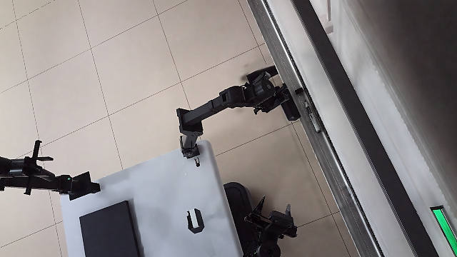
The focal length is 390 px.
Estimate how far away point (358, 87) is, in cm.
219.2
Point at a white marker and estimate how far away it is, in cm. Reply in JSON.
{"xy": [318, 130], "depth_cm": 141.9}
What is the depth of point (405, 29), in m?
1.160
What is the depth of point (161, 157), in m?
1.833
